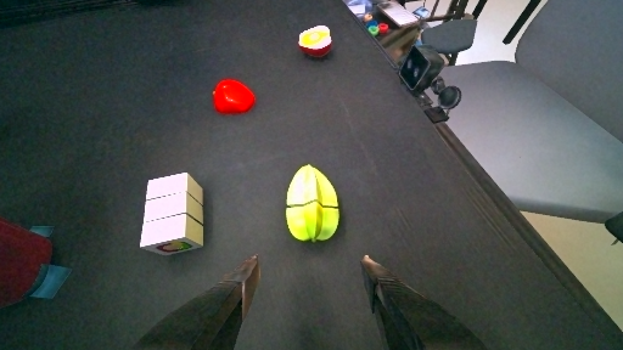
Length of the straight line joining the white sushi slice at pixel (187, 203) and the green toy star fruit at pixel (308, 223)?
0.114 meters
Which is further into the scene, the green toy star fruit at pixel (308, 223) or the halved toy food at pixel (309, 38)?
the halved toy food
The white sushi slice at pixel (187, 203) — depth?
0.214 meters
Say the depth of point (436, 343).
0.075 meters
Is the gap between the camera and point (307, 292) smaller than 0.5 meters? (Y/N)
Y
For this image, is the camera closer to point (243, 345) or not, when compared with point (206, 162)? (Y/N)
Y
